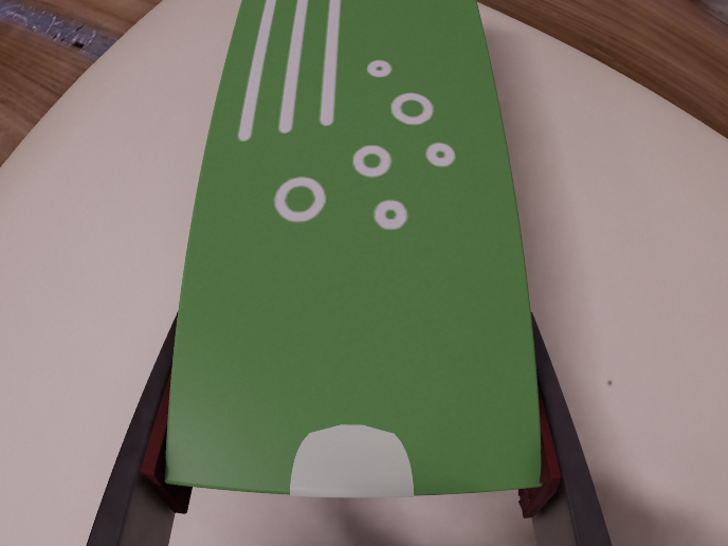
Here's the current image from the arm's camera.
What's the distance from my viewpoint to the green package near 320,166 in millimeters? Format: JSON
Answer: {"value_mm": 110}
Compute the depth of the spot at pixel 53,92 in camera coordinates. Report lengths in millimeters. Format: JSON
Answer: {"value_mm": 249}
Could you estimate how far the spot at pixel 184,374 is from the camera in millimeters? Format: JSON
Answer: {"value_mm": 93}
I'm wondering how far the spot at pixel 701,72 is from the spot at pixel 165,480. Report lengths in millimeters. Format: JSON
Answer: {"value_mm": 341}
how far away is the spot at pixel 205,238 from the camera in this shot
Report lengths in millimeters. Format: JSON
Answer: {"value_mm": 104}
